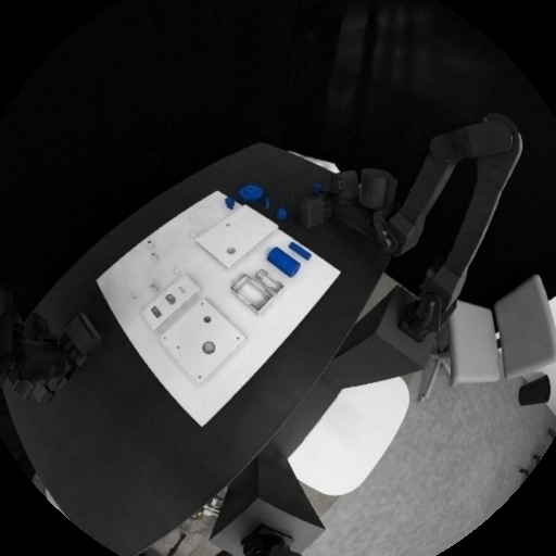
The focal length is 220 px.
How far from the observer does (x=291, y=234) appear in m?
0.491

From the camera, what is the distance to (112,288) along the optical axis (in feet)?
1.227

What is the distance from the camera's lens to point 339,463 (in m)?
0.658

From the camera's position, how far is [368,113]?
0.849 meters

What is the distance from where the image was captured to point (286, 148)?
4.436 feet

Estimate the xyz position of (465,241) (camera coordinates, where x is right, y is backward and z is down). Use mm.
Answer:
(257, -222, -50)

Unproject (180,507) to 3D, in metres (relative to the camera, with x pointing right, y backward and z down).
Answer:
(-0.157, -0.189, 0.371)

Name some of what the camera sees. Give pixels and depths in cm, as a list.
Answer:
- white task board (230, 295): 39.3 cm
- blue large disc (248, 191): 53.0 cm
- blue thick cylinder (282, 261): 40.4 cm
- chair (468, 319): 85.6 cm

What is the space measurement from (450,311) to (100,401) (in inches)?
25.97

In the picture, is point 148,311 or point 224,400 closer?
point 224,400

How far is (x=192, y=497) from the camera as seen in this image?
8.05 inches

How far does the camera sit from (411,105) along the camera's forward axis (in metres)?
0.680

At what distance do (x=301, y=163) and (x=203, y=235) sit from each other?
0.437 meters

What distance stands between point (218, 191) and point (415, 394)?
1.520m

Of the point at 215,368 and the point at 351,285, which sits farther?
the point at 351,285

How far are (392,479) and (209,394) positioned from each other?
1.374 meters

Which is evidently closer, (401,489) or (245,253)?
(245,253)

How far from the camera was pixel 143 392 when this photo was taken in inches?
11.39
